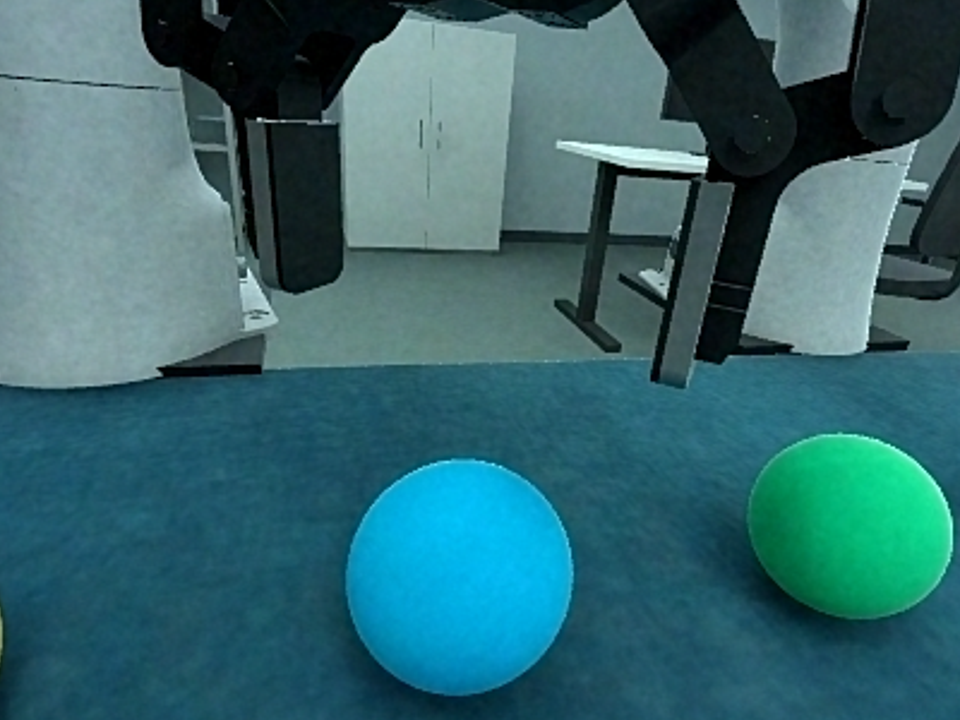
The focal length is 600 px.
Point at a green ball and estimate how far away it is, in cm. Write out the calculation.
Location: (841, 510)
Endpoints: (850, 435), (850, 618)
Size in the image = 618 − 435 = 183 px
Real size ≈ 6.0 cm
Depth = focal length × real size ÷ size in the image = 600 × 6.0 ÷ 183 = 19.7 cm
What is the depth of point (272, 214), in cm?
13.0
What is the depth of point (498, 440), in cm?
29.8
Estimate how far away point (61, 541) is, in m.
0.207
